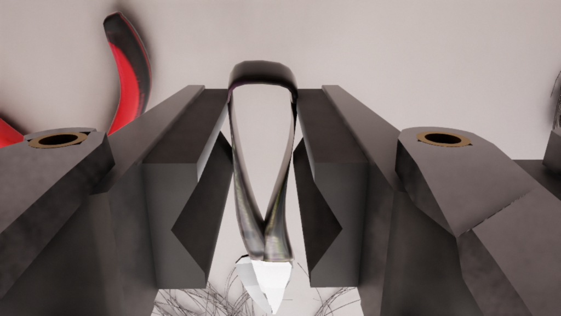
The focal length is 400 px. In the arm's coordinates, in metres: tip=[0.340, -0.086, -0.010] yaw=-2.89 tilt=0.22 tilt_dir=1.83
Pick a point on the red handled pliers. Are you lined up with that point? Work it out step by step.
Red handled pliers: at (114, 23)
Going straight down, the gripper lands at: (265, 58)
Offset right in the image ≈ -0.053 m
Offset up in the image ≈ 0.017 m
Image right, in the arm's axes = (cos(yaw), sin(yaw)) = (cos(-2.89), sin(-2.89)) = (-0.969, -0.249)
Image up, in the arm's axes = (-sin(yaw), cos(yaw)) = (0.249, -0.969)
Move = offset right × image right + offset up × image up = -0.053 × (-0.969, -0.249) + 0.017 × (0.249, -0.969) = (0.056, -0.003) m
Target = tip + move = (0.340, -0.086) + (0.056, -0.003) = (0.396, -0.089) m
Distance to move = √(0.056² + (-0.003)²) = 0.056 m
Lined up (within 0.02 m)? 0.056 ≥ 0.02, so no
